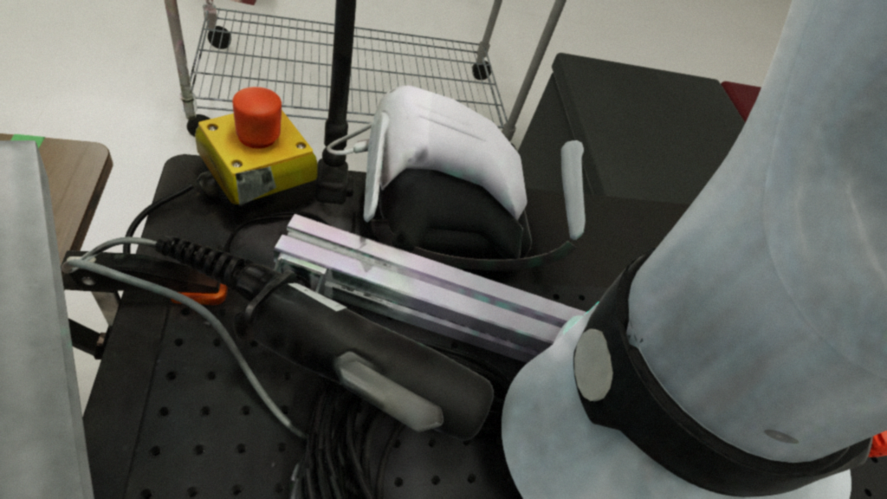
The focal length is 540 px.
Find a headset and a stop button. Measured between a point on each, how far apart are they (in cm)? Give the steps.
Headset: at (414, 145), depth ≈ 43.3 cm
Stop button: at (275, 165), depth ≈ 44.8 cm
Offset in the image plane ≈ 11.8 cm
Depth offset = 44.8 − 43.3 = 1.5 cm
Distance = √(offset in the image plane² + depth offset²) = √(11.8² + 1.5²) = 11.9 cm
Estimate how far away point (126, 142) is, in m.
1.413
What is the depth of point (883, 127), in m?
0.157
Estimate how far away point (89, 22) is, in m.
1.673
